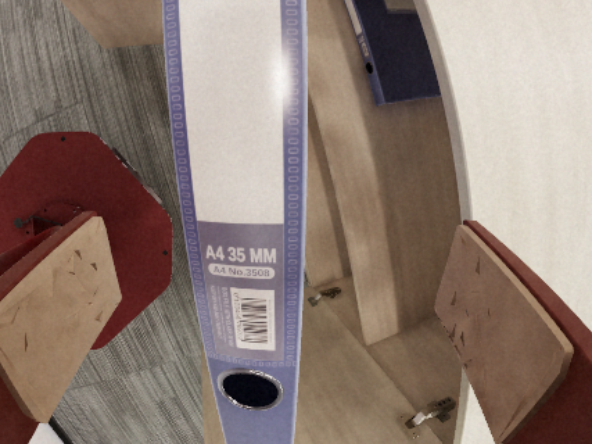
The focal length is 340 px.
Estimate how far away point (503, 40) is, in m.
0.214
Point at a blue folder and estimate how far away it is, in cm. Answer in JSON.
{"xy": [261, 104], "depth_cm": 7.7}
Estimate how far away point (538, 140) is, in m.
0.250
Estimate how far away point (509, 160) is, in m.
0.249
